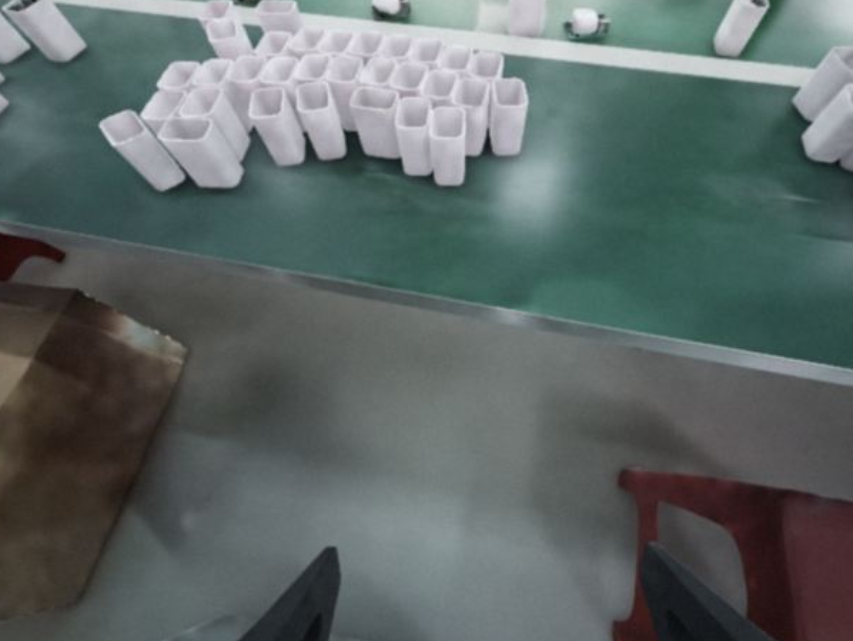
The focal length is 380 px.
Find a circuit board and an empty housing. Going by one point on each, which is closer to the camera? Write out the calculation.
Circuit board: at (591, 29), depth ≈ 49.0 cm
Empty housing: at (169, 172), depth ≈ 35.8 cm
Depths: 35.8 < 49.0
Closer to the camera: empty housing
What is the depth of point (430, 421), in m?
1.003
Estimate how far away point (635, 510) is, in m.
0.908
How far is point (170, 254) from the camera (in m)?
0.342
